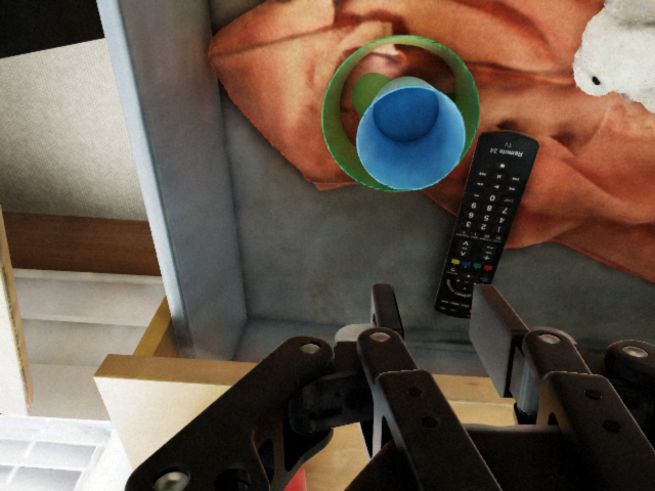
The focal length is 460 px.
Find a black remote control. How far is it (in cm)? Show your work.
Pixel: (509, 153)
Opposite edges: (457, 216), (509, 231)
Apparent span = sqrt((509 - 457)^2 + (231 - 216)^2) = 54 px
Actual span ≈ 5.0 cm
Depth = focal length * actual span / apparent span = 460 * 5.0 / 54 = 42.6 cm
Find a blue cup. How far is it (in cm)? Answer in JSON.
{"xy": [425, 148], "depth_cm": 38.4}
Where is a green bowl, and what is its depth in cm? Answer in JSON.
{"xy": [472, 105], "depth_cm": 35.9}
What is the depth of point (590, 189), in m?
0.406
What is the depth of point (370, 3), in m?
0.356
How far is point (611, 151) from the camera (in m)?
0.383
